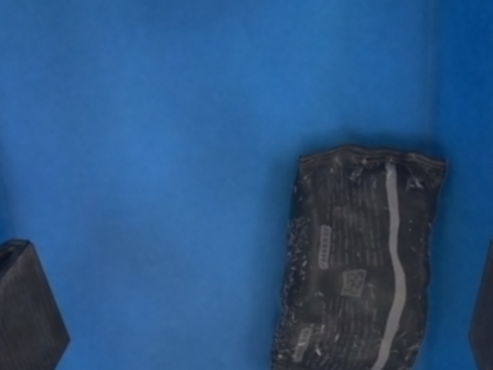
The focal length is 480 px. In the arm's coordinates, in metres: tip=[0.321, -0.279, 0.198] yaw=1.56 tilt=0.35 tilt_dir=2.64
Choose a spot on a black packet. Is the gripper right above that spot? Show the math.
Black packet: at (380, 295)
Where the gripper would land: (244, 153)
Error right in the image ≈ 0.056 m
Error up in the image ≈ -0.059 m
Image right, in the arm's axes = (cos(yaw), sin(yaw)) = (cos(1.56), sin(1.56)) = (0.011, 1.000)
Image up, in the arm's axes = (-sin(yaw), cos(yaw)) = (-1.000, 0.011)
Move = error right × image right + error up × image up = 0.056 × (0.011, 1.000) + (-0.059) × (-1.000, 0.011) = (0.060, 0.055) m
Target = tip + move = (0.321, -0.279) + (0.060, 0.055) = (0.381, -0.224) m
Length of the move = √(0.060² + 0.055²) = 0.081 m
Lined up (within 0.02 m)? 0.081 ≥ 0.02, so no
